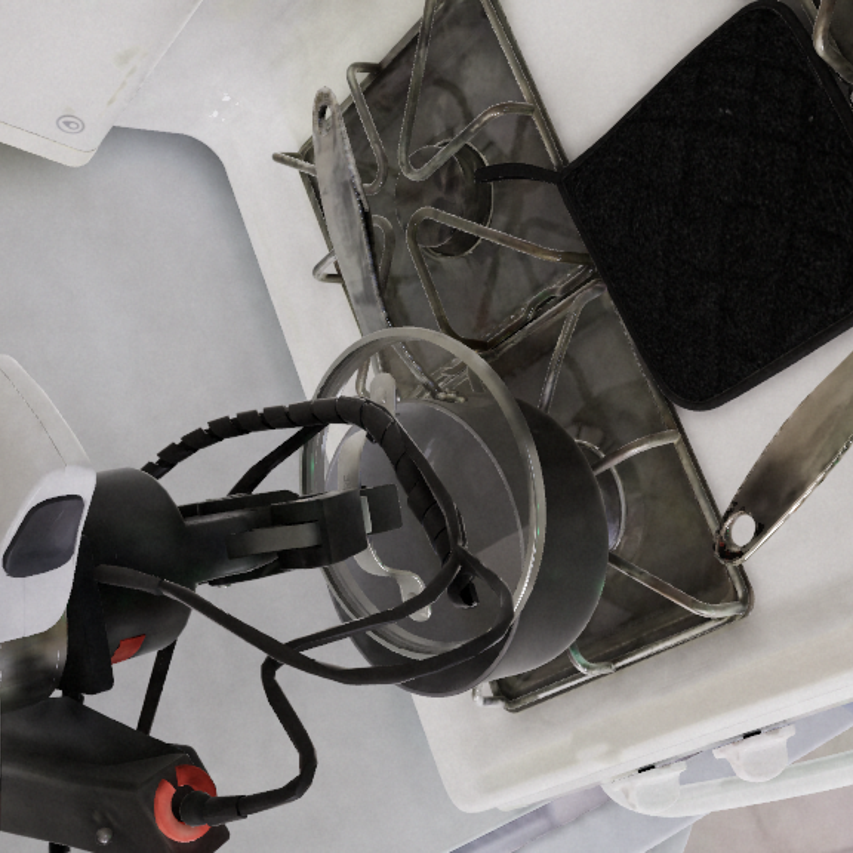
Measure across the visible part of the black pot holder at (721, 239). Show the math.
Physical span ≈ 17.6 cm
Edges: (638, 101), (796, 362)
Span in pixels = √((796 − 638)² + (362 − 101)²) = 305 px
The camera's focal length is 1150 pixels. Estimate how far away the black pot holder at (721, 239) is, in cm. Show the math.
Distance = focal length × physical span / span in pixels = 1150 × 17.6 / 305 = 66.4 cm
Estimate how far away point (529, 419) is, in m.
0.635
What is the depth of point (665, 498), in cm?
69.3
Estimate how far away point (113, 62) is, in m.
0.739
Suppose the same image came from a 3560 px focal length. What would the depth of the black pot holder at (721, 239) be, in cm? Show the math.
Distance = focal length × physical span / span in pixels = 3560 × 17.6 / 305 = 205.4 cm
